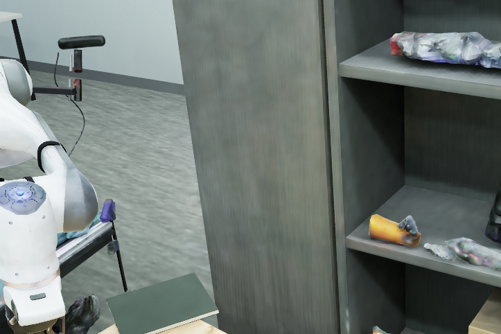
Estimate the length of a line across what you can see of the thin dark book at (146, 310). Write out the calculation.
True size ≈ 19.9 cm
Opposite edges: (114, 321), (206, 291)
Size in the image = sqrt((206 - 114)^2 + (321 - 291)^2) = 97 px
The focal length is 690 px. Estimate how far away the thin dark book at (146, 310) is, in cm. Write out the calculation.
Distance = focal length * true size / size in the image = 690 * 19.9 / 97 = 141.6 cm
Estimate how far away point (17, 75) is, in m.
1.33
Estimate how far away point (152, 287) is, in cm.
153.3
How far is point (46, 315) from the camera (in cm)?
100.7
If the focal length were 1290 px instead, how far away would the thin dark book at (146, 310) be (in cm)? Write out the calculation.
Distance = focal length * true size / size in the image = 1290 * 19.9 / 97 = 264.6 cm
